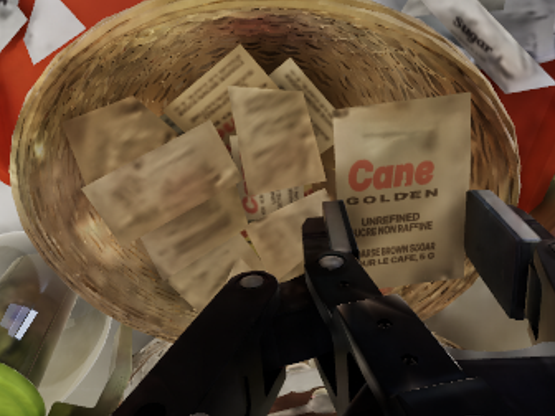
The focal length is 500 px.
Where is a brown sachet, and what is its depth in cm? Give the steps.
Position in the image: (126, 202)
Opposite edges: (101, 217), (226, 149)
Apparent size = √((226 − 101)² + (217 − 149)²) = 142 px
Real size ≈ 7.7 cm
Depth = focal length × real size ÷ apparent size = 500 × 7.7 ÷ 142 = 27.1 cm
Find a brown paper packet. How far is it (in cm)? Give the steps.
Position in the image: (430, 162)
Opposite edges: (337, 194), (468, 188)
Apparent size = √((468 − 337)² + (194 − 188)²) = 131 px
Real size ≈ 3.9 cm
Depth = focal length × real size ÷ apparent size = 500 × 3.9 ÷ 131 = 14.9 cm
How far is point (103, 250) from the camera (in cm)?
29.7
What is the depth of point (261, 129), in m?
0.250
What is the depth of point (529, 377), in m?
0.077
